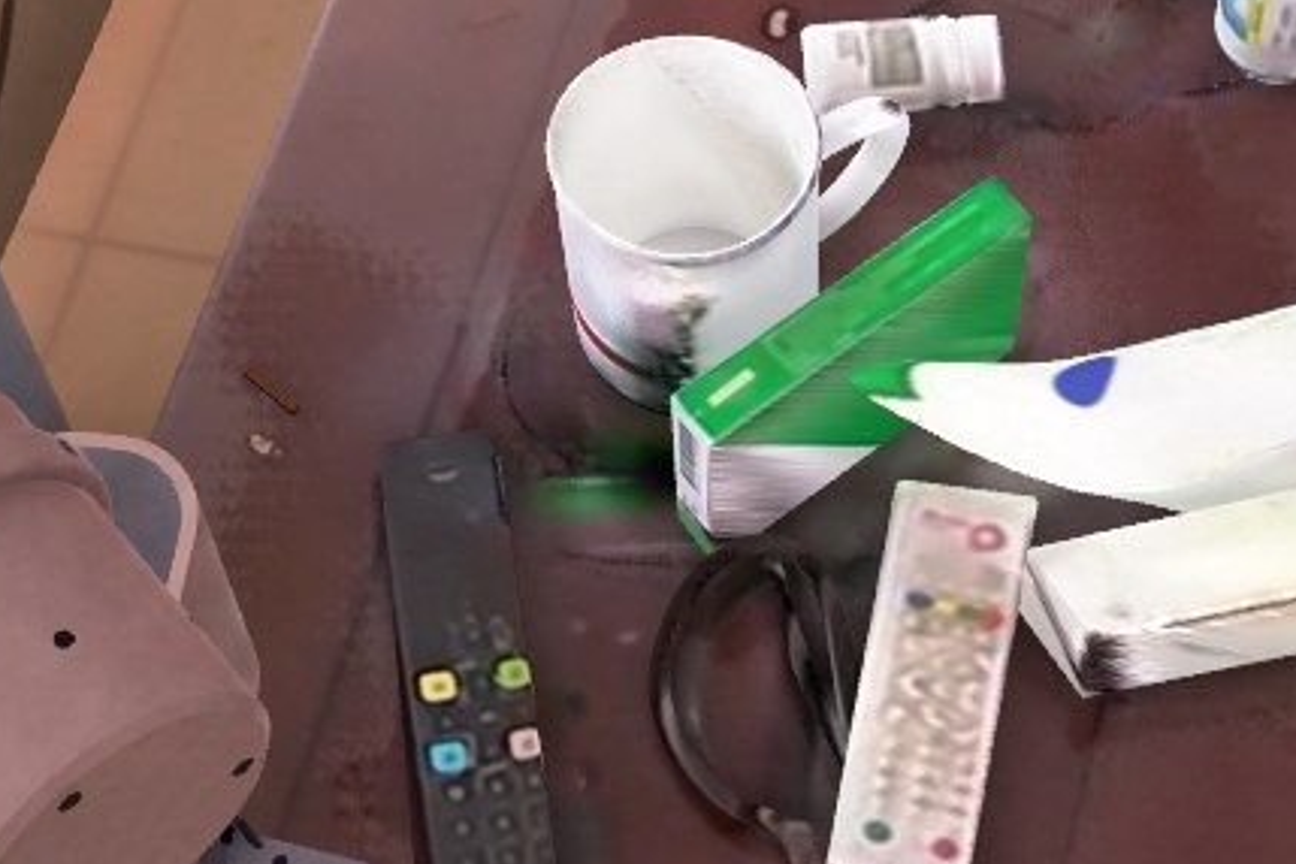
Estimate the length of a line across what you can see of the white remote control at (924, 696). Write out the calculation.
Actual span ≈ 4.2 cm
Endpoints: (858, 684), (999, 711)
Span in pixels = √((999 − 858)² + (711 − 684)²) = 144 px
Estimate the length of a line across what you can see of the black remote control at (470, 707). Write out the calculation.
Actual span ≈ 4.0 cm
Endpoints: (402, 717), (534, 699)
Span in pixels = √((534 − 402)² + (717 − 699)²) = 133 px
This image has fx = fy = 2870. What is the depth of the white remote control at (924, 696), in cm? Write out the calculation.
Depth = focal length × actual span / span in pixels = 2870 × 4.2 / 144 = 83.7 cm
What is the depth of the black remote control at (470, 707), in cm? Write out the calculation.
Depth = focal length × actual span / span in pixels = 2870 × 4.0 / 133 = 86.3 cm
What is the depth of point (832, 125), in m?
0.88
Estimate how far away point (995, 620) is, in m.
0.86
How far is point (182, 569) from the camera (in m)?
0.64
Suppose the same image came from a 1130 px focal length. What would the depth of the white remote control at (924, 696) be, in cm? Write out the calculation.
Depth = focal length × actual span / span in pixels = 1130 × 4.2 / 144 = 33.0 cm
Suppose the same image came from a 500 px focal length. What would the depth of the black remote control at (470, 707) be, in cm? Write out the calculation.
Depth = focal length × actual span / span in pixels = 500 × 4.0 / 133 = 15.0 cm
